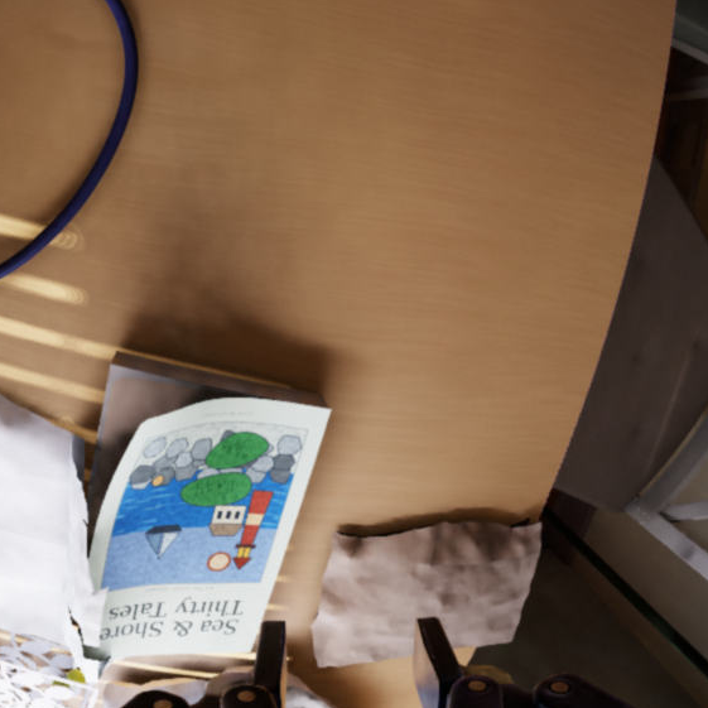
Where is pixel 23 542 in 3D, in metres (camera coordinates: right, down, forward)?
(-0.209, 0.130, 0.338)

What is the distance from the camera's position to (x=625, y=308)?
0.694 metres

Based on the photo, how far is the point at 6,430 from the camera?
306 mm

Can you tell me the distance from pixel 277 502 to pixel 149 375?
108mm

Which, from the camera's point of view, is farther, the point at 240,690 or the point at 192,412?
the point at 192,412

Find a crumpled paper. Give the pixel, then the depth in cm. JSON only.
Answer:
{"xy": [439, 574], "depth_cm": 40.6}

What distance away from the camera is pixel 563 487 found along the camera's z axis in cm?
76.6

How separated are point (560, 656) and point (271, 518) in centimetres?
92.3

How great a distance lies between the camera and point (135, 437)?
0.259m

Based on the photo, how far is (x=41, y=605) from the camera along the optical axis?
14.30 inches

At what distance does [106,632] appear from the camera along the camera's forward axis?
0.321 metres

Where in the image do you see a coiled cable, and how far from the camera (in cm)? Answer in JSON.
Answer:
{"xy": [114, 1], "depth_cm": 25.4}

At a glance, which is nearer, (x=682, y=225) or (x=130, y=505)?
(x=130, y=505)

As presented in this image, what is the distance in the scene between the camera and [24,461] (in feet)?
1.043

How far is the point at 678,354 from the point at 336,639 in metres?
0.594

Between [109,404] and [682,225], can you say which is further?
[682,225]

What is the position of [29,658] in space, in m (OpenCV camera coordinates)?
(-0.237, 0.245, 0.377)

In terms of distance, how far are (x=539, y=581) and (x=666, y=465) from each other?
37.8 centimetres

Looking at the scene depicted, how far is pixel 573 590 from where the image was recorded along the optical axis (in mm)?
1243

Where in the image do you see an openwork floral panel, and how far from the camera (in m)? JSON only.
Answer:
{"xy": [44, 707], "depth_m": 0.354}
